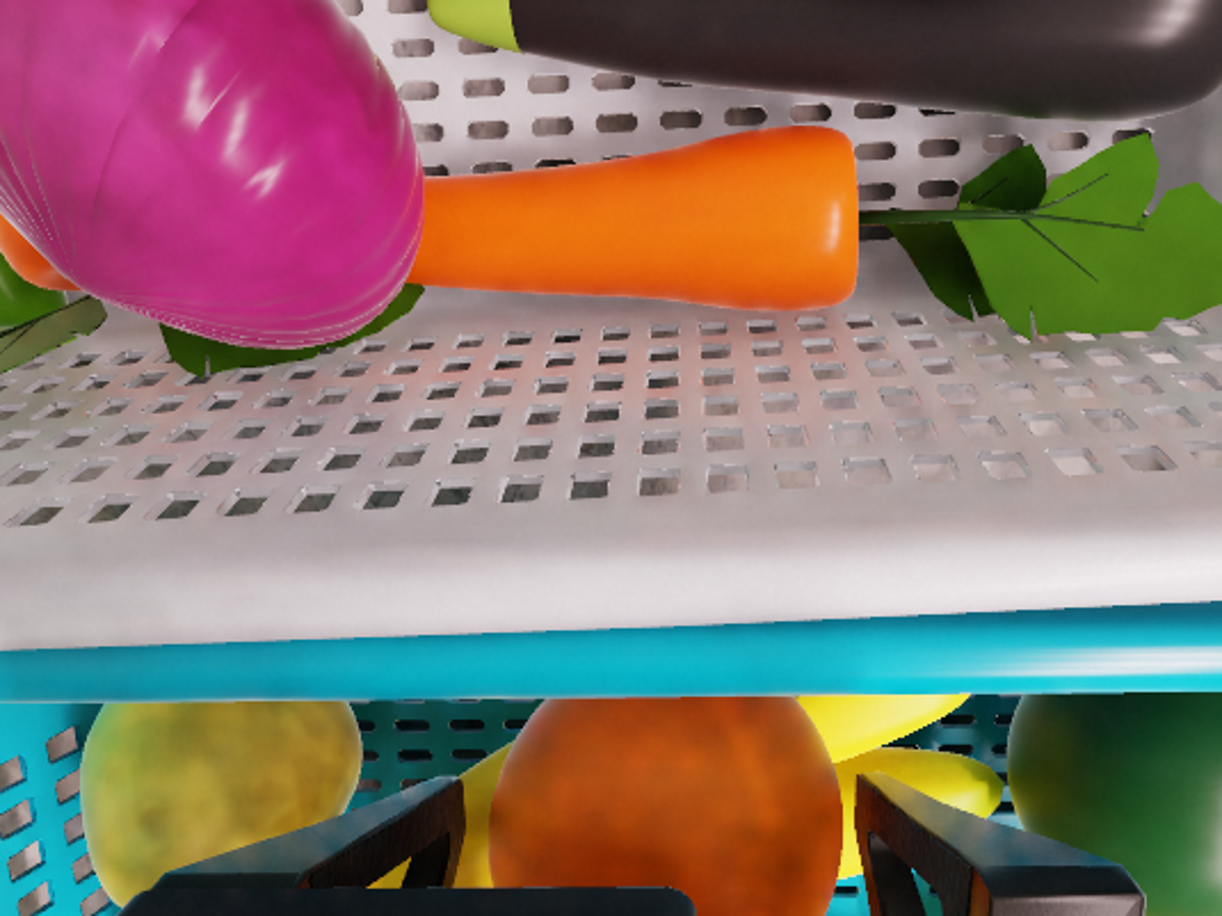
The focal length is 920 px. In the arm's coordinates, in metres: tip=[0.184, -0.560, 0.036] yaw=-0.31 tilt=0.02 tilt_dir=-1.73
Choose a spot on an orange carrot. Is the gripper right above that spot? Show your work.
Orange carrot: at (478, 231)
Going straight down, the gripper lands at: (664, 744)
Error right in the image ~ -0.037 m
Error up in the image ~ 0.113 m
Image right, in the arm's axes = (cos(yaw), sin(yaw)) = (cos(-0.31), sin(-0.31)) = (0.952, -0.305)
Image up, in the arm's axes = (-sin(yaw), cos(yaw)) = (0.305, 0.952)
Move = error right * image right + error up * image up = -0.037 * (0.952, -0.305) + 0.113 * (0.305, 0.952) = (-0.001, 0.119) m
Goal = tip + move = (0.184, -0.560) + (-0.001, 0.119) = (0.183, -0.441) m
Distance to move = sqrt((-0.001)**2 + 0.119**2) = 0.119 m
Lined up (within 0.02 m)? 0.119 >= 0.02, so no
